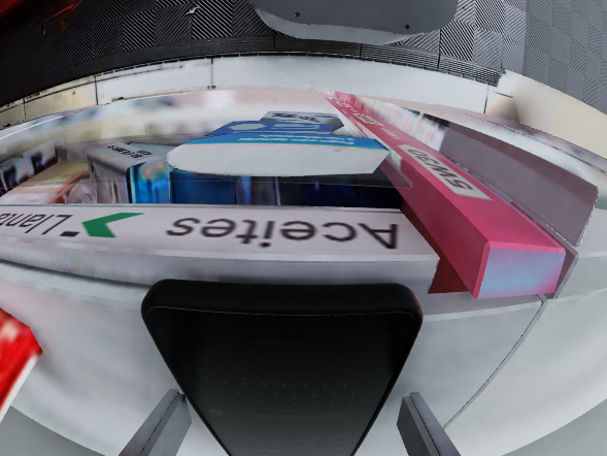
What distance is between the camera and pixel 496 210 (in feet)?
0.315

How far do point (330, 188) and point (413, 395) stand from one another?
18.4 cm

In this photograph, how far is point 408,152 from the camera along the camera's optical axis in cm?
16.6

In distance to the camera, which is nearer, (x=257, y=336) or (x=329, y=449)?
(x=257, y=336)

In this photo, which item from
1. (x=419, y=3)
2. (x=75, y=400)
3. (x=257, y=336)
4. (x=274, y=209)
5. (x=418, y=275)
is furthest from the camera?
(x=419, y=3)

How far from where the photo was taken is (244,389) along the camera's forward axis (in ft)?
0.286

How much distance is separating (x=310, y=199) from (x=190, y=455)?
0.257 meters

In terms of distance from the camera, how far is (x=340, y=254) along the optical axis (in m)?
0.090

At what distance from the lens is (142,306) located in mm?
67

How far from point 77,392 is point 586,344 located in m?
0.354

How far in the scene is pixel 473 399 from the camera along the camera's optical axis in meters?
0.127

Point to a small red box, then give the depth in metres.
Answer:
(14, 347), 0.083 metres

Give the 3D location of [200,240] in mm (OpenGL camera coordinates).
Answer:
(-36, -5, -95)

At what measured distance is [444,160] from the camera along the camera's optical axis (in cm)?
16.5

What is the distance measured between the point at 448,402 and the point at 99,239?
186 millimetres

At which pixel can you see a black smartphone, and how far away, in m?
[258, 349], 0.075 m

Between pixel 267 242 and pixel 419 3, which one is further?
pixel 419 3

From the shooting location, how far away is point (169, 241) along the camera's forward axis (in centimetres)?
9.3

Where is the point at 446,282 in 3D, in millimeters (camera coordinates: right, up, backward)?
(93, -35, -168)
